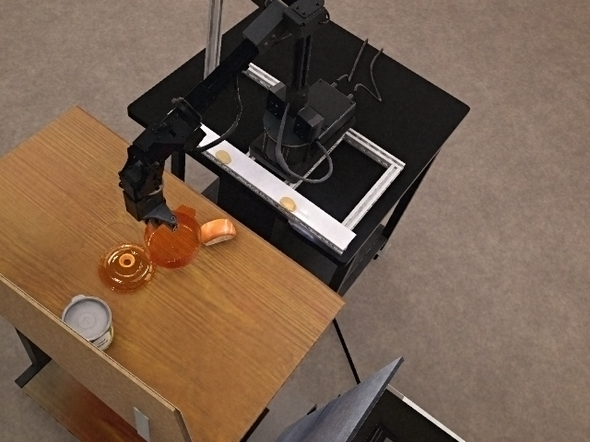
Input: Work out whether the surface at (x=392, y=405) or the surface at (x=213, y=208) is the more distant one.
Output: The surface at (x=213, y=208).
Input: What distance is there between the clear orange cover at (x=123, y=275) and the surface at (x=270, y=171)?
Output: 35.4 cm.
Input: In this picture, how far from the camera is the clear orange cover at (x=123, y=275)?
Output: 96.1 cm.
